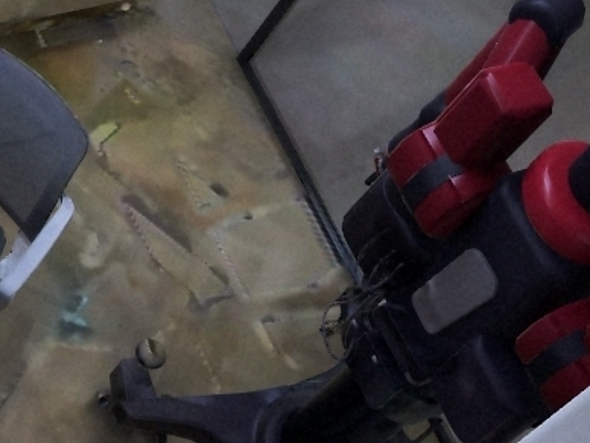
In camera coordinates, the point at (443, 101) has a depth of 14 ft.
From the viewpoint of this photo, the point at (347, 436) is 15 ft away.
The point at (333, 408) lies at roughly 15 ft from the camera.
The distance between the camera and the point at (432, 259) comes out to 14 ft.
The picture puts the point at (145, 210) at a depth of 18 ft.
